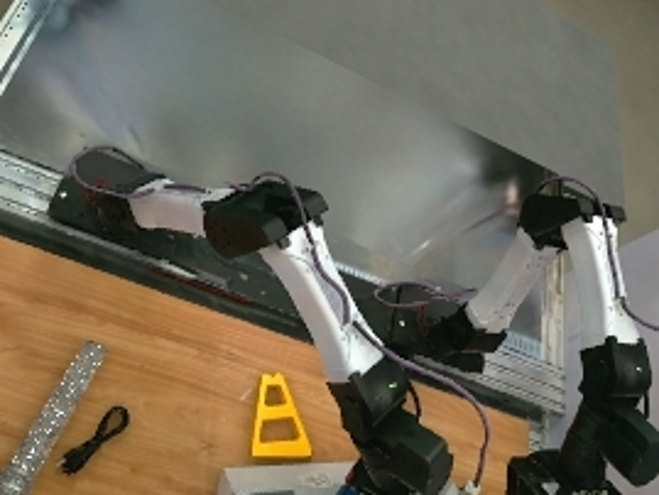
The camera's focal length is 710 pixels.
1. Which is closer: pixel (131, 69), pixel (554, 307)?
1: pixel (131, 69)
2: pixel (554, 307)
1: pixel (131, 69)
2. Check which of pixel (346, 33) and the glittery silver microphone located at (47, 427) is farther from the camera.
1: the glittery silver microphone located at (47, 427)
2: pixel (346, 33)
2: pixel (346, 33)
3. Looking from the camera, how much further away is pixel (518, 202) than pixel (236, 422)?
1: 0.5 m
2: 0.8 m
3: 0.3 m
1: 0.5 m
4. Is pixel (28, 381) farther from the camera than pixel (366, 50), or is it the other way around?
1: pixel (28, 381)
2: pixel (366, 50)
2: pixel (366, 50)
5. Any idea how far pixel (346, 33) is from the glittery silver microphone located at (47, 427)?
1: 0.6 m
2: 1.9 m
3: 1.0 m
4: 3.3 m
3: 1.0 m
